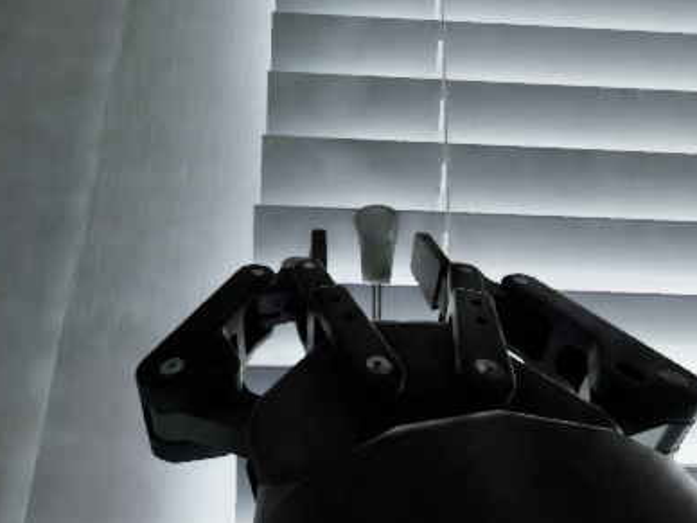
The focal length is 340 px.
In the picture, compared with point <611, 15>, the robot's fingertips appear lower.
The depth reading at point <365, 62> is 226mm.
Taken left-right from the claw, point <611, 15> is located 180mm right.
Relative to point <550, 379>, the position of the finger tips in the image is higher.
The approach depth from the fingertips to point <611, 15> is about 113mm.
